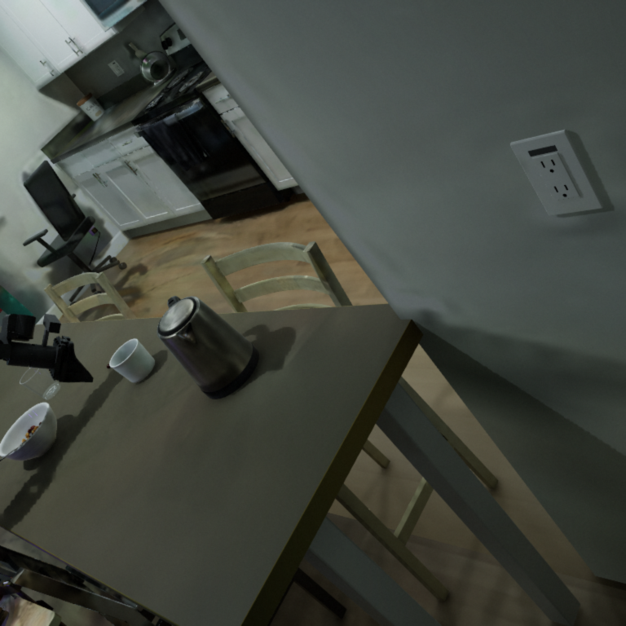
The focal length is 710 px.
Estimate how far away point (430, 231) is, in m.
1.02
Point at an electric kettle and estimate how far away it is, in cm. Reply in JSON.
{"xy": [185, 333], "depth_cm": 132.7}
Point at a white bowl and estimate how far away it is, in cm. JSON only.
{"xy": [49, 425], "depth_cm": 172.5}
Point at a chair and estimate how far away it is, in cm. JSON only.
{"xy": [224, 288], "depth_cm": 193.7}
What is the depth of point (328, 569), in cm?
114.3
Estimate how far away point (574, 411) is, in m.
1.19
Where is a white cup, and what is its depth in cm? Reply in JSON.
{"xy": [137, 365], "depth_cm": 168.3}
